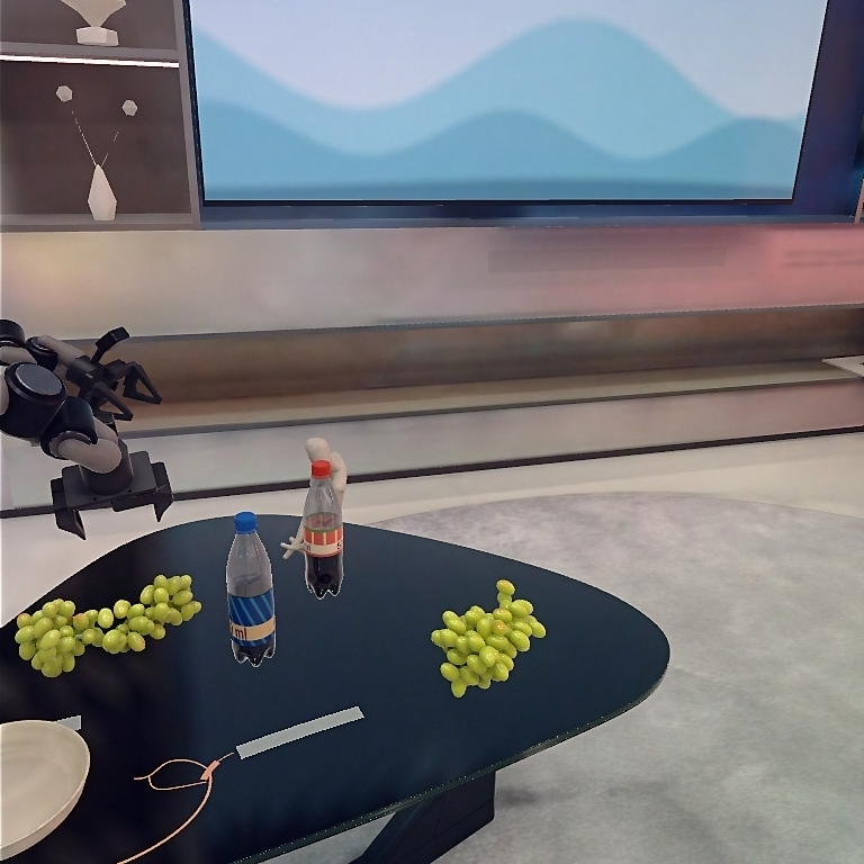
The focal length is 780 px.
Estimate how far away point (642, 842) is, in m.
1.315
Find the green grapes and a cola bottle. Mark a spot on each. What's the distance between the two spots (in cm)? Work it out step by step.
Green grapes: at (51, 642), depth ≈ 105.2 cm
Cola bottle: at (323, 538), depth ≈ 125.1 cm
Gap across the image ≈ 35.7 cm
Depth gap = 125.1 − 105.2 = 19.9 cm
Distance = √(gap across the image² + depth gap²) = √(35.7² + 19.9²) = 40.9 cm
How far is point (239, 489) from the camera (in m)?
2.519
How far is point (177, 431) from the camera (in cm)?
239.2
